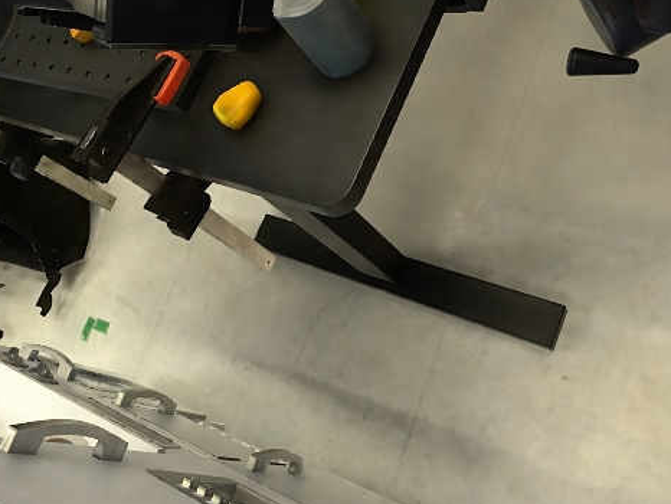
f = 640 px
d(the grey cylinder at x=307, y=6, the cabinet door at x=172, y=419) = 761 millimeters
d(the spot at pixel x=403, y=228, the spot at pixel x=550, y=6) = 510 millimeters
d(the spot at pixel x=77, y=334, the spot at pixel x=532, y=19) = 1173 millimeters
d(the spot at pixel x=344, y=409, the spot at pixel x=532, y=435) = 312 millimeters
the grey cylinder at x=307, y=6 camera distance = 355 millimeters
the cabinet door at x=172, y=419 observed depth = 967 millimeters
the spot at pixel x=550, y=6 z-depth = 1188 millimeters
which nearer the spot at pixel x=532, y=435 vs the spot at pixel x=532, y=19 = The spot at pixel x=532, y=435
